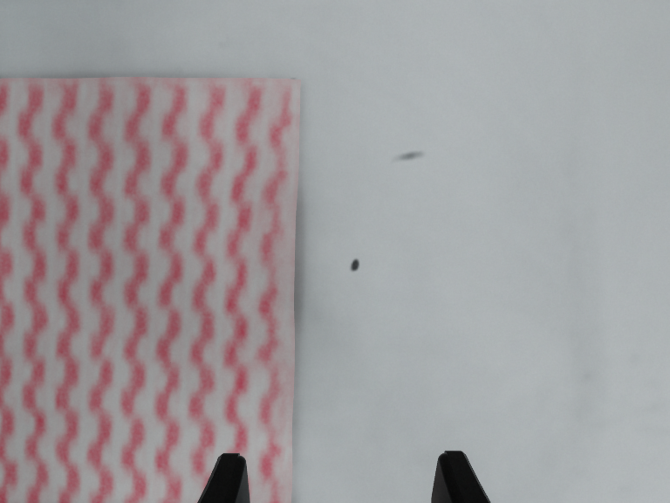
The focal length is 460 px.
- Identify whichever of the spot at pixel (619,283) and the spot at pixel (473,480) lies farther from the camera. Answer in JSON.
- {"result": "spot at pixel (619,283)"}
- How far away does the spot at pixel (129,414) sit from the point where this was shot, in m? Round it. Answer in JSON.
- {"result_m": 0.20}
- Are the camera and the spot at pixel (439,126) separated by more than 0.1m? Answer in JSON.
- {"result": true}
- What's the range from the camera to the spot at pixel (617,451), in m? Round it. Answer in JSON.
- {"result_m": 0.19}
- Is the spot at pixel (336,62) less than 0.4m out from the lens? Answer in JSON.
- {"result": true}
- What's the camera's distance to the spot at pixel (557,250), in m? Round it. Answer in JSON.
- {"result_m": 0.19}
